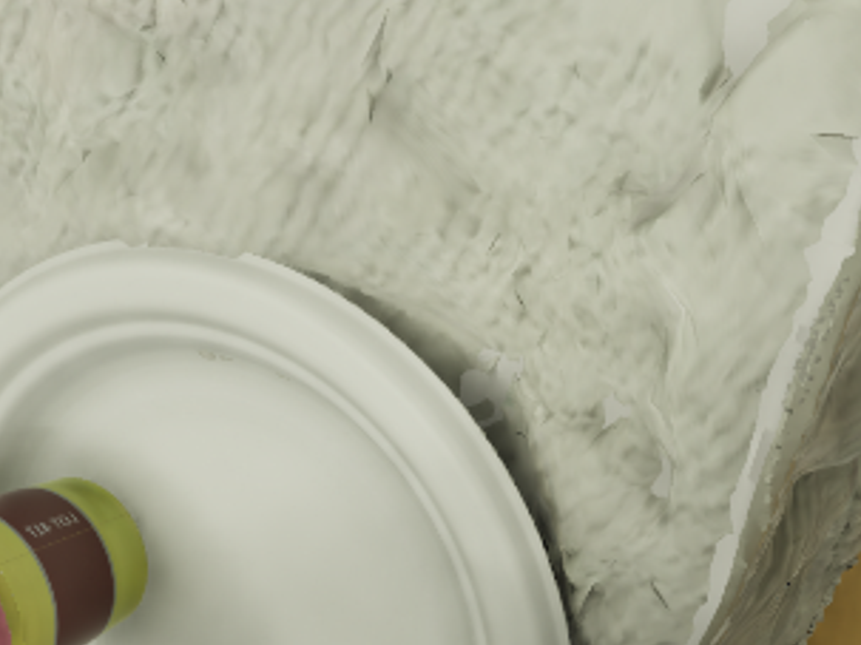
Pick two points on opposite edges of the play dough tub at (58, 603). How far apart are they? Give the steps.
Actual size: about 3.8 cm
Opposite edges: (14, 488), (87, 644)
Size in the image = sqrt((87 - 14)^2 + (644 - 488)^2) = 172 px
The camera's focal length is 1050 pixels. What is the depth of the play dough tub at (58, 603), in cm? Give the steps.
Distance = focal length * actual size / size in the image = 1050 * 3.8 / 172 = 23.2 cm
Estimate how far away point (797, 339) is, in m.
0.169
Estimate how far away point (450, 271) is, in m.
0.191
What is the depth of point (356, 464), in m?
0.213
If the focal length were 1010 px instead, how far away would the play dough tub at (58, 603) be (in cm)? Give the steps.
Distance = focal length * actual size / size in the image = 1010 * 3.8 / 172 = 22.3 cm
